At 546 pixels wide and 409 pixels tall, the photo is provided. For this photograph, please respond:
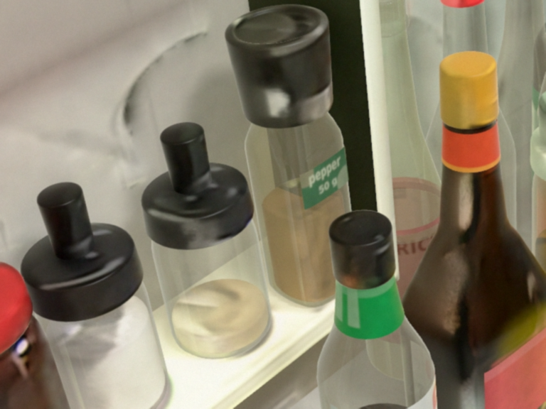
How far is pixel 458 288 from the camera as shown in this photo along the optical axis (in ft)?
2.179

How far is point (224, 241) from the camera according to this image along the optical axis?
596 millimetres

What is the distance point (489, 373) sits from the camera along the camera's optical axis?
68.1cm

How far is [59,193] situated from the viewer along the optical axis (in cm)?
54.9

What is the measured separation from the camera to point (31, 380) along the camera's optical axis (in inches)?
20.74

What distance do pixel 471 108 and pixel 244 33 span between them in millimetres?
135

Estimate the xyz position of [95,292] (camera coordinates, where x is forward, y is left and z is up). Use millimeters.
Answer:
(551, 90, -45)

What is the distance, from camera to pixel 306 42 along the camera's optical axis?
0.571 metres

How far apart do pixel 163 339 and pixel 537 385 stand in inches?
10.05

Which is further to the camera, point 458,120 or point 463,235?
point 463,235

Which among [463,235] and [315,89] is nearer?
[315,89]

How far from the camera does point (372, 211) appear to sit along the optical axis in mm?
539

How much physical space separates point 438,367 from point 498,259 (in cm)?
8.3

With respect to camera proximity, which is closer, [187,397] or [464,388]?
[187,397]

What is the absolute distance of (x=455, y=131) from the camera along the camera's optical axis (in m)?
0.625

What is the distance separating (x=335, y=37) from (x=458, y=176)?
110 millimetres

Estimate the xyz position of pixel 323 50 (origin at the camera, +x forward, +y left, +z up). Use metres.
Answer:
(0.585, -0.028, 0.083)
